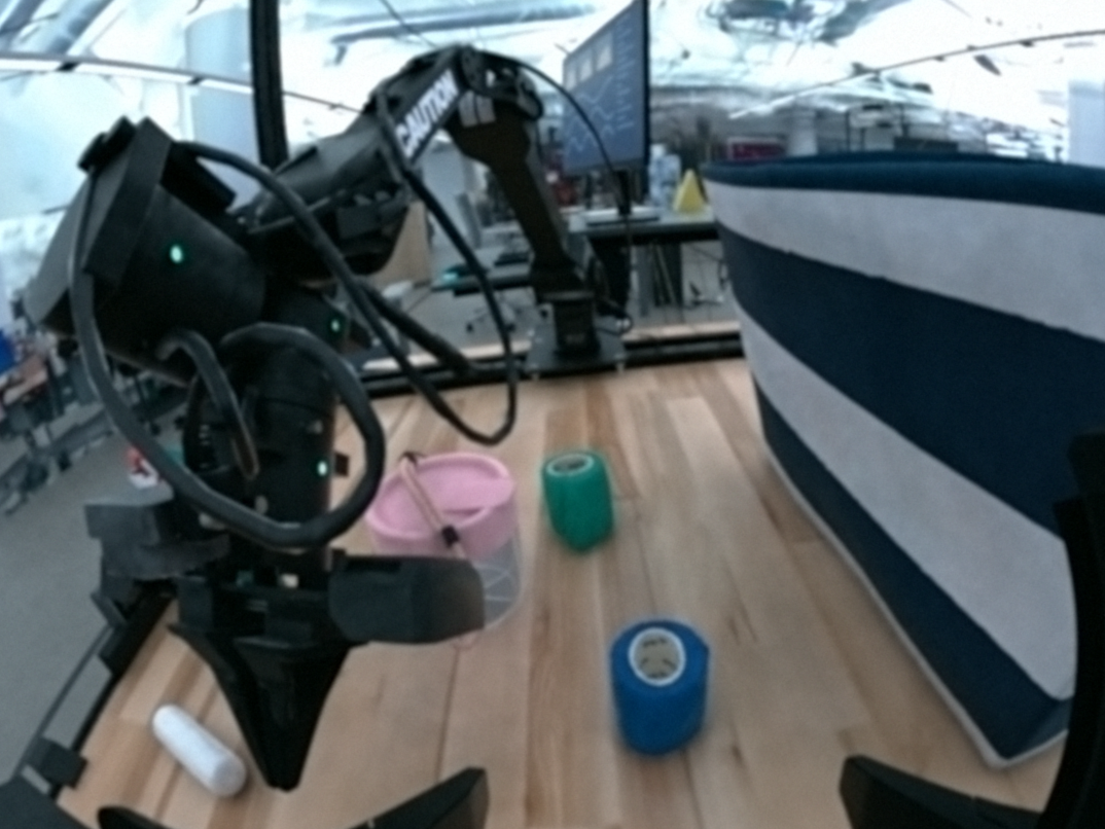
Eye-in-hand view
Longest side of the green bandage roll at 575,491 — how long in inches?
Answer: I'd guess 2.8 inches.
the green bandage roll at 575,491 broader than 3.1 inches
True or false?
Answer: false
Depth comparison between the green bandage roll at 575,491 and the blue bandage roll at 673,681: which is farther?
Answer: I think the green bandage roll.
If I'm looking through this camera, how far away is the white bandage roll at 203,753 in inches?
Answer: Close to 7.1 inches.
